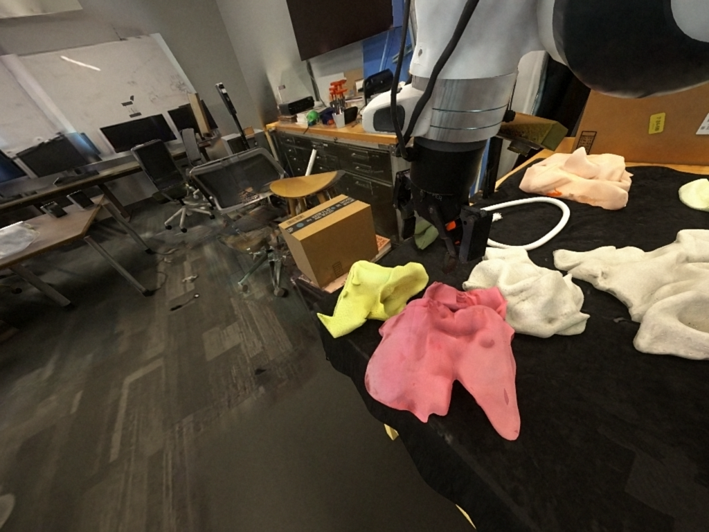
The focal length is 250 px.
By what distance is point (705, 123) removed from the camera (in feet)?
2.045

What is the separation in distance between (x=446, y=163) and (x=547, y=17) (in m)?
0.106

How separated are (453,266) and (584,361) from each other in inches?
9.35

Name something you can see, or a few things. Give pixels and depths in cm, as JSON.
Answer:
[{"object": "mesh chair", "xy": [240, 172], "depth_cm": 146.0}, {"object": "closed cardboard box", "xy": [349, 235], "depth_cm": 102.5}, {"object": "yellow towel", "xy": [384, 303], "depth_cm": 48.0}, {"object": "white towel", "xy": [542, 292], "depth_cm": 36.4}, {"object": "stool", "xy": [313, 187], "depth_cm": 143.2}]

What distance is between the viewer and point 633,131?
713mm

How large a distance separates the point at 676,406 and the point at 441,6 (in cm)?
49.1

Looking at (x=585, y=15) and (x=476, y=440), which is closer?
(x=585, y=15)

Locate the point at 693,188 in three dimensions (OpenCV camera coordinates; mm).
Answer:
(771, -177, 561)

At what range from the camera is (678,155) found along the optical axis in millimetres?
682

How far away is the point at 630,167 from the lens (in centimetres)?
71.0

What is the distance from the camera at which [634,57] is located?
111mm

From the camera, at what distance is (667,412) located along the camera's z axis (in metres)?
0.293

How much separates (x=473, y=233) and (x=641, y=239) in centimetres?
52.9

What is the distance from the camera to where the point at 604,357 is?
351 millimetres

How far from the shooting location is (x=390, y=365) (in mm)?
367

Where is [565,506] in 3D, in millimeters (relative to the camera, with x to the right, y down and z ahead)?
(216, 246, 252)

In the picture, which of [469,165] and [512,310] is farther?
[512,310]

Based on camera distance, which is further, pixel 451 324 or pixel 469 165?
pixel 451 324
